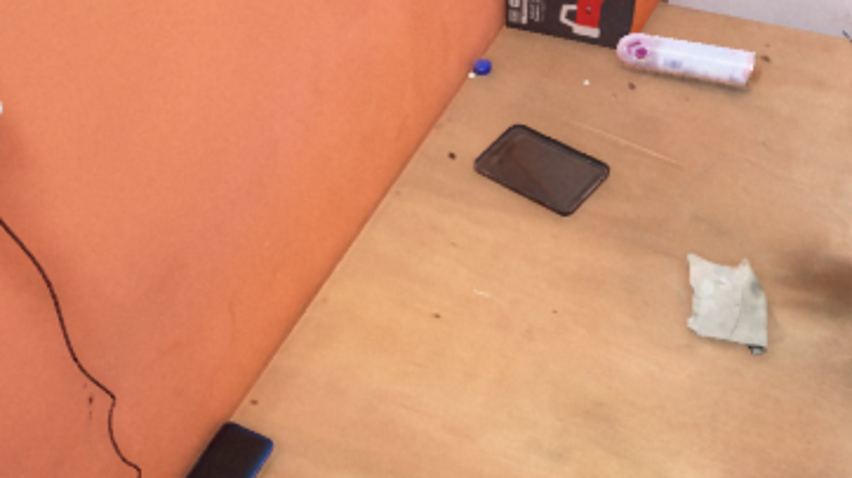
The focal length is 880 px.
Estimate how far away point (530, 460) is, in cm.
104.6
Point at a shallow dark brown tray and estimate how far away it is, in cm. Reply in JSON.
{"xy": [533, 158], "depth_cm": 133.0}
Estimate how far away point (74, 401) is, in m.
0.85
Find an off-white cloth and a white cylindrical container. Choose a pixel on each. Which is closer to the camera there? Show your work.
Off-white cloth: at (735, 304), depth: about 112.7 cm
White cylindrical container: at (723, 71), depth: about 134.3 cm
Comparison: 112.7 < 134.3
Closer to the camera: off-white cloth
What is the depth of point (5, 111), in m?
0.66
